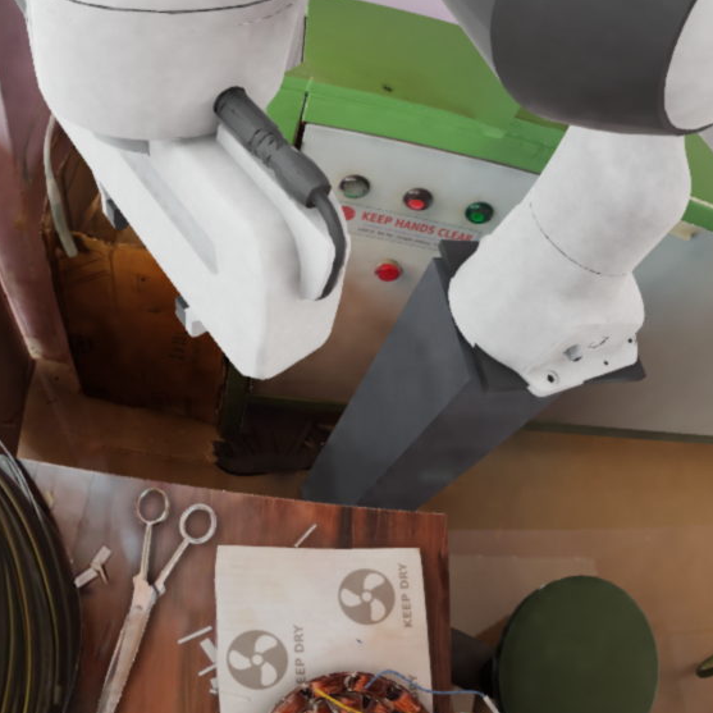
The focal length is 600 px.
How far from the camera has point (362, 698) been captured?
0.365 m

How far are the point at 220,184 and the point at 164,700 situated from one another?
345 millimetres

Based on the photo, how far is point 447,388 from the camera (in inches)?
23.00

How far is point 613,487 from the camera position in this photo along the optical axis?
1.468 m

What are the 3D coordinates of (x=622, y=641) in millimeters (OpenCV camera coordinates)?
(407, 432, 775)

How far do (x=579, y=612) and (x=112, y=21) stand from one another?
89.4 centimetres

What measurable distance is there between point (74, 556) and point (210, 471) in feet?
2.831

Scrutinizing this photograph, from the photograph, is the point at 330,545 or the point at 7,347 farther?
the point at 7,347

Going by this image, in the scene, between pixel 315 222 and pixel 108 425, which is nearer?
pixel 315 222

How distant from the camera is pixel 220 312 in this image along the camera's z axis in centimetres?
20.2

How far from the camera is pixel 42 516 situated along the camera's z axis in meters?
0.375

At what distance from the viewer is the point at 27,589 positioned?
12.95 inches

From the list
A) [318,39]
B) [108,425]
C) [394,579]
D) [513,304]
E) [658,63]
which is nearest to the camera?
[658,63]

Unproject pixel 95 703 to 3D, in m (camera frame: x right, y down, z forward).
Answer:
(-0.176, 0.232, 0.328)

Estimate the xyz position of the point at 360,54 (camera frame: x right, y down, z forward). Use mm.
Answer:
(5, -358, 647)

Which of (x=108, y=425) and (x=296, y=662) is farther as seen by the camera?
(x=108, y=425)

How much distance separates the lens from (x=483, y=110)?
64.3 cm

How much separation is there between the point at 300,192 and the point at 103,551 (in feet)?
1.099

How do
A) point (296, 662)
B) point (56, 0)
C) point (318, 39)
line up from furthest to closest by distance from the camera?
1. point (318, 39)
2. point (296, 662)
3. point (56, 0)

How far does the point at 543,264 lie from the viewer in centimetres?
46.0

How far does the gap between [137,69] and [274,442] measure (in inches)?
45.11

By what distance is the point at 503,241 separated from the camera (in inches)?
19.68

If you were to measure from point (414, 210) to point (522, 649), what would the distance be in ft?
1.986
